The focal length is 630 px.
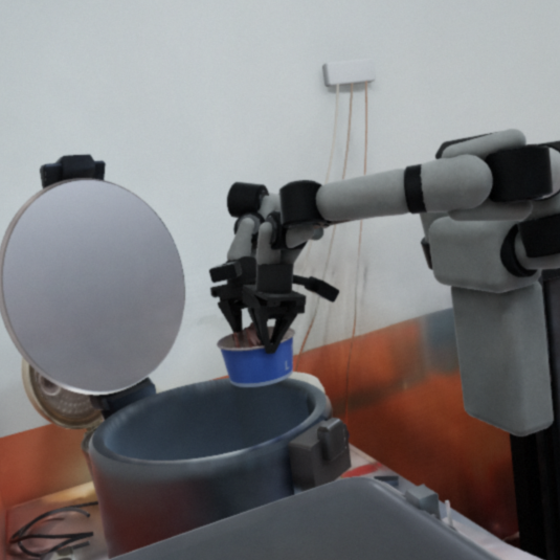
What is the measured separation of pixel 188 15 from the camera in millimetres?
1575

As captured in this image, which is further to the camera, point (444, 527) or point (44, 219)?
point (44, 219)

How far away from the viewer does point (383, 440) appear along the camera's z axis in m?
1.906

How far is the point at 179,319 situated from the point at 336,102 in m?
0.820

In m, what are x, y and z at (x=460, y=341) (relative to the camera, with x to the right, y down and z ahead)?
(0.358, 0.123, 1.265)

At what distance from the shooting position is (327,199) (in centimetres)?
86.1

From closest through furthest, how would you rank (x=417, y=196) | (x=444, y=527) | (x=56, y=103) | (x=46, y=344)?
(x=444, y=527)
(x=417, y=196)
(x=46, y=344)
(x=56, y=103)

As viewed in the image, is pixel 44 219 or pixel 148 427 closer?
pixel 44 219

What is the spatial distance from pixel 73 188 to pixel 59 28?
593 mm

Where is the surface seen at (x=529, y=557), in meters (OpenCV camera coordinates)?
(0.393, 0.438, 0.998)

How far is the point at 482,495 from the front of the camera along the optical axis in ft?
6.813

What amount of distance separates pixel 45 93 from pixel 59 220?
55.6cm

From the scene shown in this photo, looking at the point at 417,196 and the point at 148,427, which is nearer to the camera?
the point at 417,196

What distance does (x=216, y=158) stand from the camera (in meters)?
1.633

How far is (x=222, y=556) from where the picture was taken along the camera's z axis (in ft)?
1.721

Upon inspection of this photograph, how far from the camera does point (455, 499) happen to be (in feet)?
6.674

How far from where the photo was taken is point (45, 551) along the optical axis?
1.270 m

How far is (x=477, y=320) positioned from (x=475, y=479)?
1.068m

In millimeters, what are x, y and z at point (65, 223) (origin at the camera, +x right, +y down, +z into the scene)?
(-360, -95, 1054)

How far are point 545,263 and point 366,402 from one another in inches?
36.65

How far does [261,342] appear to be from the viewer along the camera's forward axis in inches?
39.51

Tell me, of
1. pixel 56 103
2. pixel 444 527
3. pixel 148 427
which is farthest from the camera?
pixel 56 103

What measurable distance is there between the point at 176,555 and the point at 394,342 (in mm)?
1427
